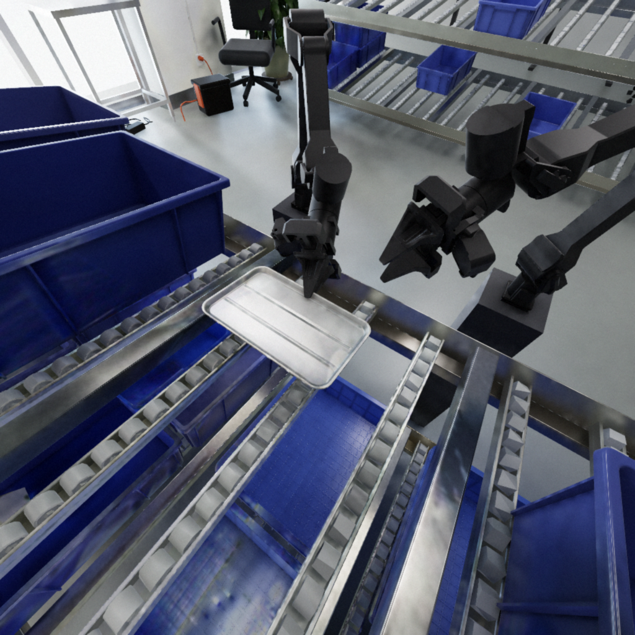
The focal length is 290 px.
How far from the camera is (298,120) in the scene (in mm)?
642

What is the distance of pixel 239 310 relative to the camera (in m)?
0.469

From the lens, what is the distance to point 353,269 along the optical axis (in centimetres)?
178.7

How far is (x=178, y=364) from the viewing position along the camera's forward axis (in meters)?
0.891

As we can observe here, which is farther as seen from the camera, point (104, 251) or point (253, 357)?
point (253, 357)

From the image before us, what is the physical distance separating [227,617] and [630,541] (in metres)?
0.794

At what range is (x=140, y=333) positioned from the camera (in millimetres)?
540

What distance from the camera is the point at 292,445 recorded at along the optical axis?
0.950m

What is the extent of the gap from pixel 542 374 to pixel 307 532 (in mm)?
711

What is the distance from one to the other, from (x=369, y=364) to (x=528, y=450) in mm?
742

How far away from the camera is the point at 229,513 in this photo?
0.749 m

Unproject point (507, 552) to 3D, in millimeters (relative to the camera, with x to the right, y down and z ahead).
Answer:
(243, 300, 367)

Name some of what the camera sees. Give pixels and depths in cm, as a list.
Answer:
- silver tray [315, 333]: 45.1 cm

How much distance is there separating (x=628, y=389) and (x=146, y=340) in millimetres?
2015

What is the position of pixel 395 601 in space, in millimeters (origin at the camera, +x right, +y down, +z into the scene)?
(82, 299, 302)

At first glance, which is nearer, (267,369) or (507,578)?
(507,578)

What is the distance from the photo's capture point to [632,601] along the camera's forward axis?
33.6 cm

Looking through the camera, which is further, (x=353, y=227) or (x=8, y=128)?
(x=353, y=227)
